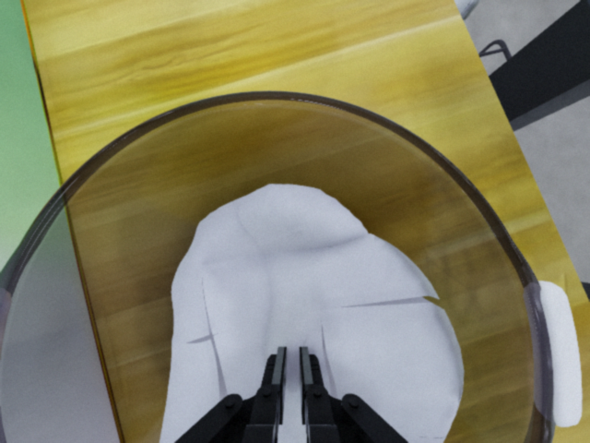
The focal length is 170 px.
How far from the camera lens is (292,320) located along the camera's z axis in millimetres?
159

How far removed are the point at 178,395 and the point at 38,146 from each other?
0.41 m

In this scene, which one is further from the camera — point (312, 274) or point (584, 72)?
point (584, 72)

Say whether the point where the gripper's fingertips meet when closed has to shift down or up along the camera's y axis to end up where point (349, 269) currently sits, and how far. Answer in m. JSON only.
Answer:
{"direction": "up", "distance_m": 0.064}

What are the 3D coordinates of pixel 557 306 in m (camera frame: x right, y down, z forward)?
(0.172, 0.056, 0.112)

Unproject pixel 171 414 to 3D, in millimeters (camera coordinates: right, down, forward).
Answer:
(-116, 182, 161)

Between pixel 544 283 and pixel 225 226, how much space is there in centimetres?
26.6

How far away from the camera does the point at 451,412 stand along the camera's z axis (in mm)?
109

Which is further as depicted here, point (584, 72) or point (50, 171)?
point (584, 72)

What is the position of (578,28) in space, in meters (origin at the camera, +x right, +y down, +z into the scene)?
(0.536, -0.365, 0.323)

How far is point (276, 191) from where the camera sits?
168 mm

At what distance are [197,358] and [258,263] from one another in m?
0.11

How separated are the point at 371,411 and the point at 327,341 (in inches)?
2.02

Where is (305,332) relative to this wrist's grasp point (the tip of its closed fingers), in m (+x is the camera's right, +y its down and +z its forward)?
(0.010, -0.016, 0.014)

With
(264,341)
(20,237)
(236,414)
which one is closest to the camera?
(236,414)

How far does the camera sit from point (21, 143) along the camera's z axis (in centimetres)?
24.7

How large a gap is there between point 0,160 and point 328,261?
0.44 meters

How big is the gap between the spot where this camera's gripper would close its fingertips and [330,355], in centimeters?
2.9

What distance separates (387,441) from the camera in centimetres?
7.2

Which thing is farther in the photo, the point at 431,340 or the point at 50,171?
the point at 50,171

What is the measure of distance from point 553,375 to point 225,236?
0.908 ft

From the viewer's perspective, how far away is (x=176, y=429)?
15.4 cm

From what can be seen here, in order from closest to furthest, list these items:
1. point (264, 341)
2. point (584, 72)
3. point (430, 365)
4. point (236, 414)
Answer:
point (236, 414)
point (430, 365)
point (264, 341)
point (584, 72)

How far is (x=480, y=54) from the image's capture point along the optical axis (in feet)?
2.98

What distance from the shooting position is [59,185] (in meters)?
0.27

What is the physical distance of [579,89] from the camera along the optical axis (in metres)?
0.36

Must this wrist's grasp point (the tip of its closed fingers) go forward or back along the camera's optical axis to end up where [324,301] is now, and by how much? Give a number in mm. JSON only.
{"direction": "forward", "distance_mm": 23}
